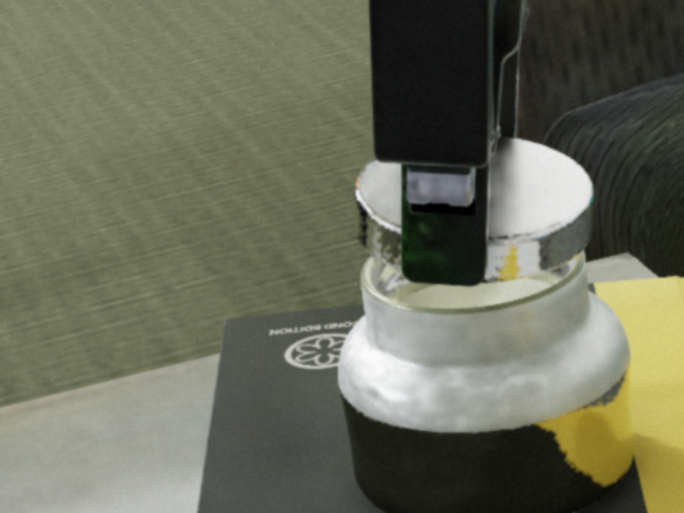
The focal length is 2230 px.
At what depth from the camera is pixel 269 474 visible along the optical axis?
636mm

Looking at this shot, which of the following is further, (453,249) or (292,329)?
(292,329)

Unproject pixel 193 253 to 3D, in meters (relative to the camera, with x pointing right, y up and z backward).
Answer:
(-0.146, 0.003, -2.191)

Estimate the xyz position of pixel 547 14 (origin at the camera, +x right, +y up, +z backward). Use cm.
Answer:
(11.7, 13.9, -127.7)

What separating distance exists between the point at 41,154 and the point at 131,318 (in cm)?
50.4

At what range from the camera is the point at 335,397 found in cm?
67.6

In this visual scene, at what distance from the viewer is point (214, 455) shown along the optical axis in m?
0.652

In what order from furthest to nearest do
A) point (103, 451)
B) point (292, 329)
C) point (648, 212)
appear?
point (648, 212)
point (103, 451)
point (292, 329)

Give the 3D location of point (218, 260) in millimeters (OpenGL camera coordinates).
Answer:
(-120, -4, -2167)

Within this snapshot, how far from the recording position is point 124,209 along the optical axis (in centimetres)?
232.6

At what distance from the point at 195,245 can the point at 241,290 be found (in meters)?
0.133

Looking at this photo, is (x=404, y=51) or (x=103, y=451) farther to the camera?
(x=103, y=451)

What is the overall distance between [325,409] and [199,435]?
0.196 m

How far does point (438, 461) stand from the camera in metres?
0.585

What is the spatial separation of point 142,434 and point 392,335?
29.5 cm

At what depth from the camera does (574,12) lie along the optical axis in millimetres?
1279

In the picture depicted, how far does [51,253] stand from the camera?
7.345 feet

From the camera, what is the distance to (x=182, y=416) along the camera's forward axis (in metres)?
0.875

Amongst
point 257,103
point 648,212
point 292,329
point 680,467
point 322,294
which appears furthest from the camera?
point 257,103

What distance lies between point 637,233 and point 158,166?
132.3cm

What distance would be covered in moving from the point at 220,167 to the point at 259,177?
6.1 cm

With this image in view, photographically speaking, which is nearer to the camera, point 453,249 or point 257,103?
point 453,249

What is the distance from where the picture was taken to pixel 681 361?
0.674 m
